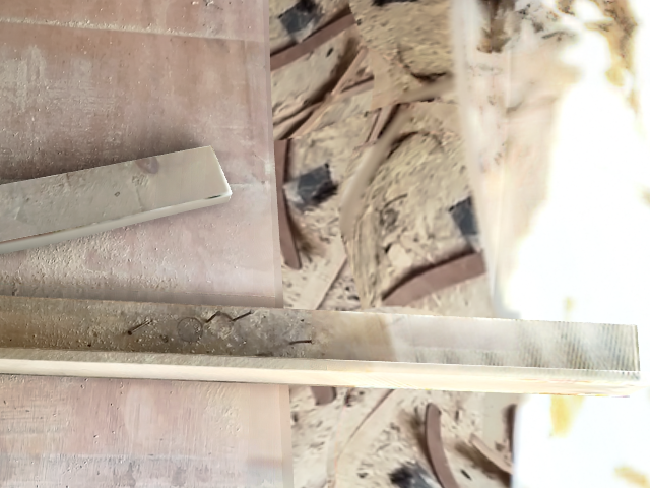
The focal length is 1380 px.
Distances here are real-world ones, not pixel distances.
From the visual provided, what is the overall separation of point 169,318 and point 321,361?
0.490 ft

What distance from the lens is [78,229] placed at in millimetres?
1300

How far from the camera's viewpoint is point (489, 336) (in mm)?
1338

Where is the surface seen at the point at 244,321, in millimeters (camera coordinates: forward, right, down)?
(1296, -76, 73)

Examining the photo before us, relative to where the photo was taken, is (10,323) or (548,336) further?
(548,336)

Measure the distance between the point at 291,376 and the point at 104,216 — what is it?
0.234 meters

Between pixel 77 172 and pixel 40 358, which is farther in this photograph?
pixel 77 172

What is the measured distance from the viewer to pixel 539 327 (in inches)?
53.16

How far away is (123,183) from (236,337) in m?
0.184

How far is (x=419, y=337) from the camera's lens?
4.344 feet

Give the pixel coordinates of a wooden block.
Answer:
(168, 185)

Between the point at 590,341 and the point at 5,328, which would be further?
the point at 590,341

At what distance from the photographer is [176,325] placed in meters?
1.282

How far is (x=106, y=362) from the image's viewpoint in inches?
47.99

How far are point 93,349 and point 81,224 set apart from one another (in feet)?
0.398

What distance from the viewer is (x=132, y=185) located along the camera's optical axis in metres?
1.317

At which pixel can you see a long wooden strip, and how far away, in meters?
(87, 345), 1.261 meters

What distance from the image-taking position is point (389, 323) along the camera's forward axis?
1322mm

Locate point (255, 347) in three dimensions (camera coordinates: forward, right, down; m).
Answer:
(1.291, -0.065, 0.097)
